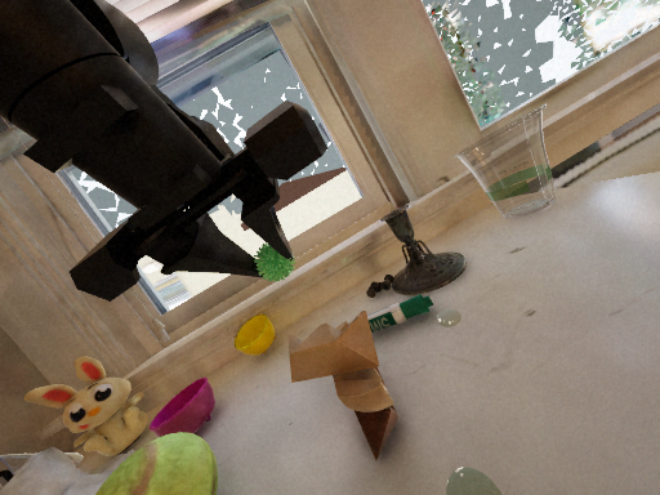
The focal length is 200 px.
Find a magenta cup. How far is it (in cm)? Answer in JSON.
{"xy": [196, 398], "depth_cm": 21.9}
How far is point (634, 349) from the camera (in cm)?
9.4
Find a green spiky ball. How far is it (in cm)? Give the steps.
Pixel: (270, 258)
Opposite edges: (254, 255), (289, 273)
Span in pixels = √((289 - 254)² + (273 - 255)²) = 39 px
Actual span ≈ 3.8 cm
Depth = focal length × actual span / span in pixels = 200 × 3.8 / 39 = 19.5 cm
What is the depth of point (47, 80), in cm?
8.0
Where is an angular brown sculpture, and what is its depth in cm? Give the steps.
Pixel: (312, 364)
Opposite edges: (288, 354), (372, 338)
Span in pixels = √((372 - 288)² + (354 - 338)²) = 86 px
Actual span ≈ 5.1 cm
Depth = focal length × actual span / span in pixels = 200 × 5.1 / 86 = 11.9 cm
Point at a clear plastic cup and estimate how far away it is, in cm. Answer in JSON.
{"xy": [513, 146], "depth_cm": 22.7}
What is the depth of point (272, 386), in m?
0.222
